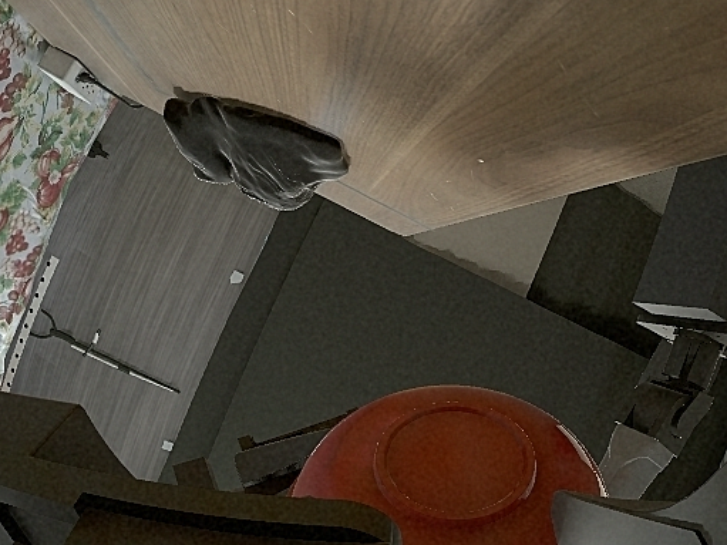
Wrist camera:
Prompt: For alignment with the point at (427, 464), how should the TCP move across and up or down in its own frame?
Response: 0.2 centimetres left, 1.7 centimetres down

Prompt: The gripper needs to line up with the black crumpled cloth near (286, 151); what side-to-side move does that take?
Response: 14.9 centimetres left

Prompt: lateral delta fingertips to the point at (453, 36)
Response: 1.1 centimetres right

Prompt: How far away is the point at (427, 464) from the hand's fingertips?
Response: 4.1 centimetres

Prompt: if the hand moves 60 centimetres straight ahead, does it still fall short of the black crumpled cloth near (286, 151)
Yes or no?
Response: no

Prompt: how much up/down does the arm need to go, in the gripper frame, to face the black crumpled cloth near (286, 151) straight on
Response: 4.4 centimetres up

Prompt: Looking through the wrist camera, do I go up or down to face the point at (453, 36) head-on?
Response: up

